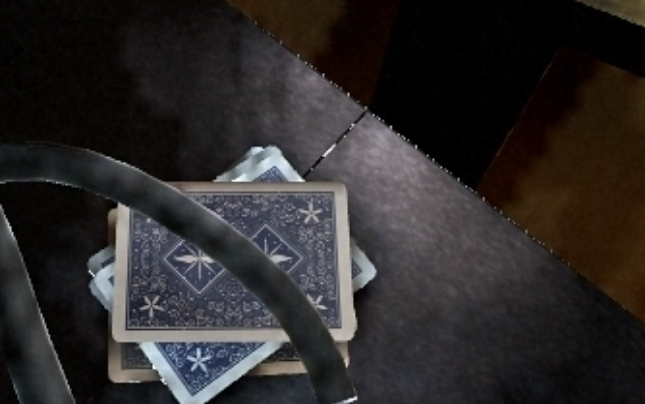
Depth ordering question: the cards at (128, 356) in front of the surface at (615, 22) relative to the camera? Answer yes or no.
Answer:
Yes.
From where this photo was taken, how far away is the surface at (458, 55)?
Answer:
Around 59.8 cm.
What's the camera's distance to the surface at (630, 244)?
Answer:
Around 121.9 cm.
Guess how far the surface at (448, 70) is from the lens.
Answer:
Around 61.6 cm.
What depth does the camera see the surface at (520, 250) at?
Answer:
Around 39.9 cm.
